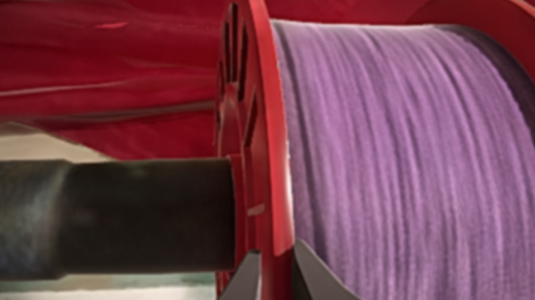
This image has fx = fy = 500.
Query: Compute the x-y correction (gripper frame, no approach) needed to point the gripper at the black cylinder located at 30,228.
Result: Left: 8.6 cm / down: 2.3 cm.
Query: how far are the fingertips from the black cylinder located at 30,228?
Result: 10.0 cm.
